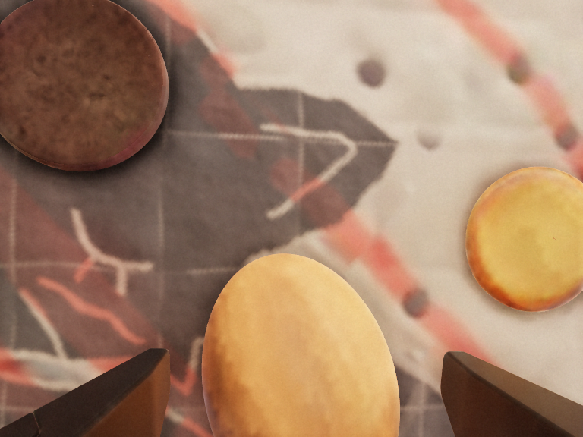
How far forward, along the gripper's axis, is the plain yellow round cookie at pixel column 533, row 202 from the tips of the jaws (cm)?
About 3.6cm.
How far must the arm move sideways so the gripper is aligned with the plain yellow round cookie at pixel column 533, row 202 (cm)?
It's 6.6cm right.
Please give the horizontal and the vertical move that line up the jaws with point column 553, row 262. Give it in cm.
Correction is 7.1cm right and 1.5cm up.
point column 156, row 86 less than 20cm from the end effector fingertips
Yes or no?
Yes
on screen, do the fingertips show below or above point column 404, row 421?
The fingertips appear above point column 404, row 421 in the picture.
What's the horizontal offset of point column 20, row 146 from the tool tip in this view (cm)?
Looks like 6.9cm left.
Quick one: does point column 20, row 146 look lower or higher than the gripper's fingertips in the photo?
In the photo, point column 20, row 146 appears higher than the gripper's fingertips.
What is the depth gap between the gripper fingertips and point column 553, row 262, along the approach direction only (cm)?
3.1cm more.
